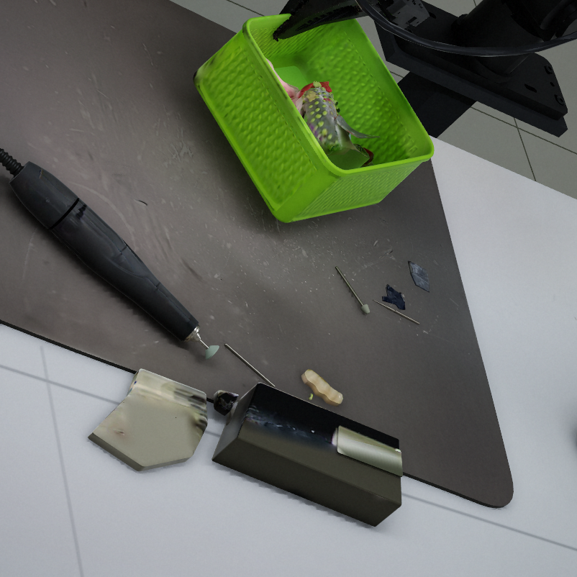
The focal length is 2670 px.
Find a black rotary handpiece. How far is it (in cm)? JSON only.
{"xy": [121, 268], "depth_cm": 177.9}
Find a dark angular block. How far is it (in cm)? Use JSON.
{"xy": [280, 441], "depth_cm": 177.1}
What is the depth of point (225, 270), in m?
1.90
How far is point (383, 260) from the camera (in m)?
2.05
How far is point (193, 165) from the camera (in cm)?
195.4
